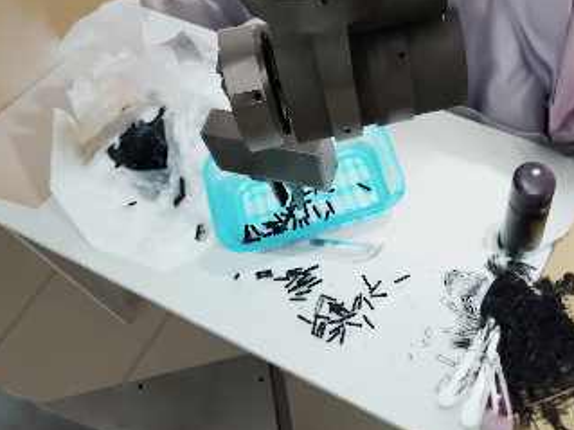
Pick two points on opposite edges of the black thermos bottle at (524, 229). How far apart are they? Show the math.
Real span ≈ 5.6 cm
Edges: (504, 224), (543, 234)
Span in the image = √((543 − 504)² + (234 − 224)²) = 40 px
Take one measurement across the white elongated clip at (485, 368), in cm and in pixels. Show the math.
Real span ≈ 14.9 cm
Edges: (466, 427), (499, 327)
Span in the image = √((499 − 466)² + (427 − 327)²) = 105 px
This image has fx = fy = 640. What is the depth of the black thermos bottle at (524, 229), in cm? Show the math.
Depth = focal length × real span / span in the image = 640 × 5.6 / 40 = 89.6 cm
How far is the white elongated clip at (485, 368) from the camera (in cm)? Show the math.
Depth = focal length × real span / span in the image = 640 × 14.9 / 105 = 90.8 cm
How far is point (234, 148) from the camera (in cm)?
84.1
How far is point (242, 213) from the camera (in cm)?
104.0
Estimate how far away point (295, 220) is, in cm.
102.2
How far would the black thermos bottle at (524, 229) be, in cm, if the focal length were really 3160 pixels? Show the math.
Depth = focal length × real span / span in the image = 3160 × 5.6 / 40 = 442.4 cm
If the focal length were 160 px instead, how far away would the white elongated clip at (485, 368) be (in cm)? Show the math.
Depth = focal length × real span / span in the image = 160 × 14.9 / 105 = 22.7 cm
